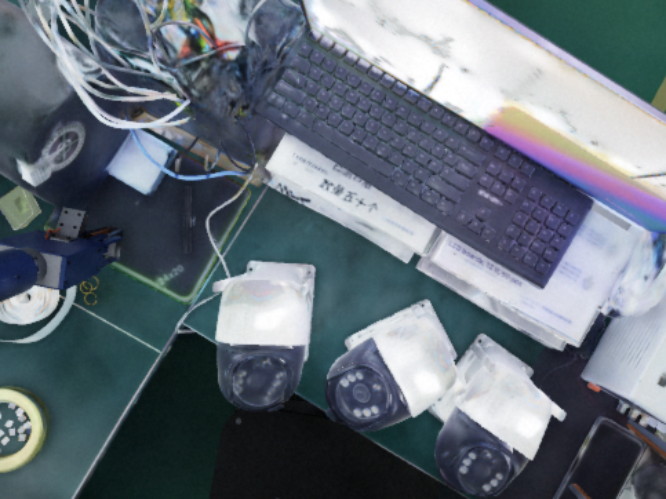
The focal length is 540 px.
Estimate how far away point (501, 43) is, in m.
0.460
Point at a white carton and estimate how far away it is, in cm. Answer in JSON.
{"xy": [593, 273], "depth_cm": 73.0}
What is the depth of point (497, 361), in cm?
70.7
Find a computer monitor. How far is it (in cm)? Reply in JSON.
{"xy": [640, 185], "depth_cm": 58.1}
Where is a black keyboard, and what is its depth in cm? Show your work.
Position in the image: (361, 119)
Edges: (397, 202), (452, 113)
Apparent size = sqrt((452 - 397)**2 + (202 - 113)**2) = 105 px
True size ~ 13.8 cm
Depth = focal length * true size / apparent size = 540 * 13.8 / 105 = 71.0 cm
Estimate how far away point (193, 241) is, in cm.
79.5
